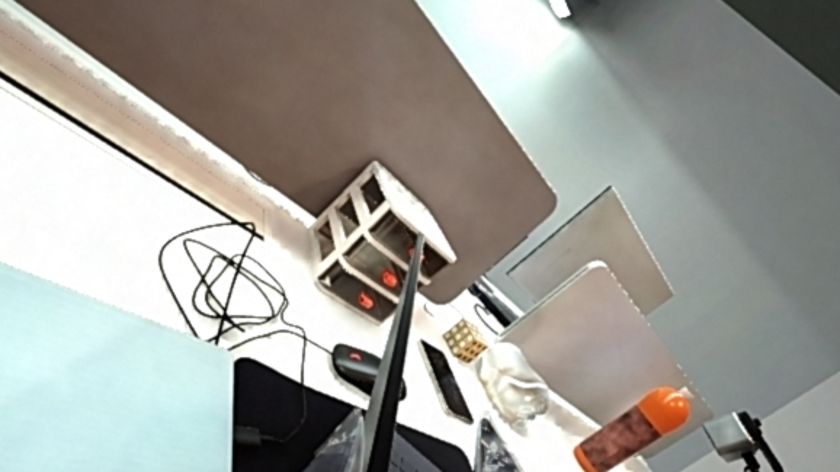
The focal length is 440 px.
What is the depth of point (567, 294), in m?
1.005
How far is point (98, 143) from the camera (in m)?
0.439
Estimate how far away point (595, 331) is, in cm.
113.1
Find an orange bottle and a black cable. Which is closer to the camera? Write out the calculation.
Orange bottle: pixel (654, 413), depth ≈ 97.6 cm
Black cable: pixel (250, 442), depth ≈ 31.8 cm
Comparison: 31.8 < 97.6
Closer: black cable
